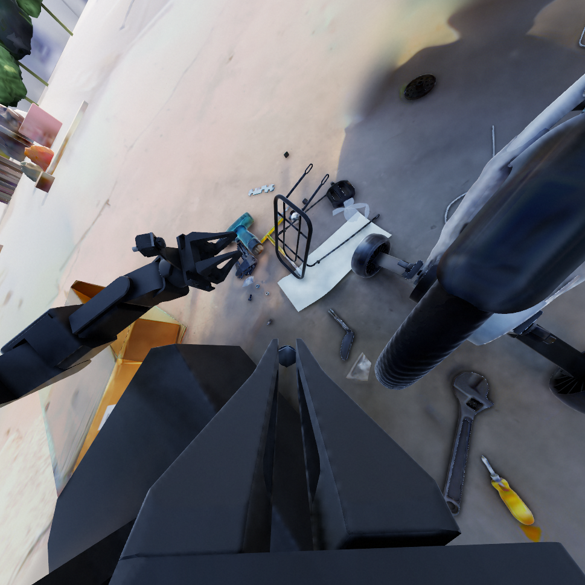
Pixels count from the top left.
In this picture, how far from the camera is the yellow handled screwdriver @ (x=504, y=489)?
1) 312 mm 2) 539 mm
1

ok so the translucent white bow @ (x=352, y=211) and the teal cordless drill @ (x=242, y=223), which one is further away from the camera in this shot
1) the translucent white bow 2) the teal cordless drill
2

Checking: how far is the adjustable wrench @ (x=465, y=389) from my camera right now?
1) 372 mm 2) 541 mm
1

